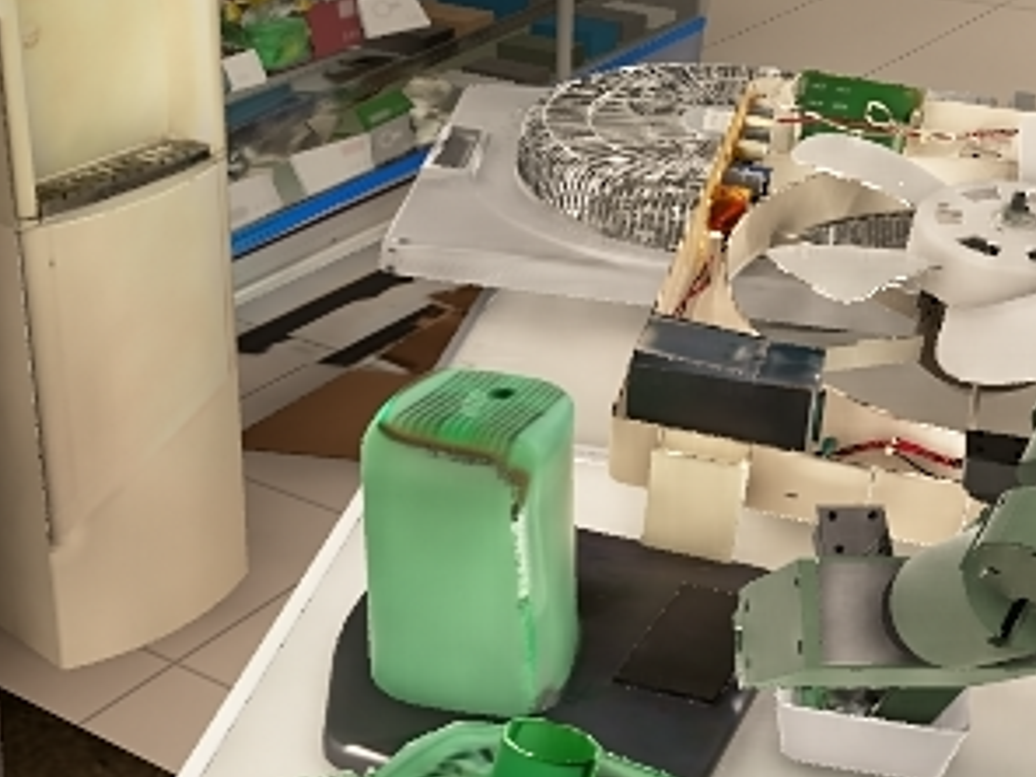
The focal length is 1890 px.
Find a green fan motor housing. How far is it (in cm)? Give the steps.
Location: (484, 435)
Opposite edges: (465, 367), (471, 713)
Apparent size = √((471 - 465)² + (713 - 367)²) = 346 px
Real size ≈ 16.9 cm
Distance from the camera = focal length × real size / apparent size = 1890 × 16.9 / 346 = 92.3 cm
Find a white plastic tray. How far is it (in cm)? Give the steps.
Location: (890, 740)
Opposite edges: (781, 733), (965, 733)
Apparent size = 965 - 781 = 184 px
Real size ≈ 8.1 cm
Distance from the camera = focal length × real size / apparent size = 1890 × 8.1 / 184 = 83.2 cm
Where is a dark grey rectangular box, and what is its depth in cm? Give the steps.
Location: (747, 369)
Opposite edges: (630, 363), (825, 402)
Apparent size = √((825 - 630)² + (402 - 363)²) = 199 px
Real size ≈ 10.4 cm
Distance from the camera = focal length × real size / apparent size = 1890 × 10.4 / 199 = 98.8 cm
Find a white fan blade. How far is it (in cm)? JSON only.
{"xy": [1027, 327], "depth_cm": 103.9}
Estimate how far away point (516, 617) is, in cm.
88.6
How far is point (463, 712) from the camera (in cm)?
91.4
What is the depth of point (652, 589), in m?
1.02
